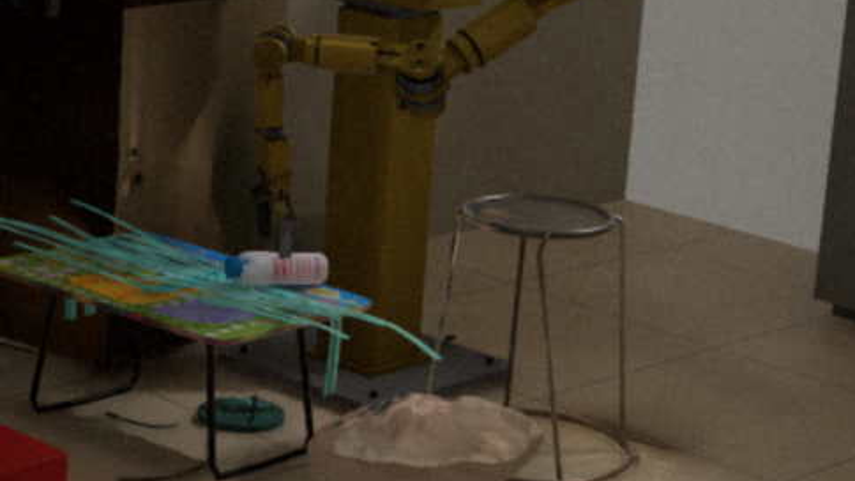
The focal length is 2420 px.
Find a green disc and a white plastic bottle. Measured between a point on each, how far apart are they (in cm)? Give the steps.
Green disc: pixel (255, 416), depth ≈ 458.4 cm
White plastic bottle: pixel (267, 271), depth ≈ 439.7 cm
Difference across the image ≈ 28.2 cm
Depth difference = 458.4 - 439.7 = 18.7 cm
Total distance = sqrt(difference across the image^2 + depth difference^2) = sqrt(28.2^2 + 18.7^2) = 33.8 cm
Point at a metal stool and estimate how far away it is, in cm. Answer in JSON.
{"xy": [534, 211], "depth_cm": 451.5}
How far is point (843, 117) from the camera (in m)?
5.529
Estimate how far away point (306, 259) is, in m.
4.444
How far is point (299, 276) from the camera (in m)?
4.434
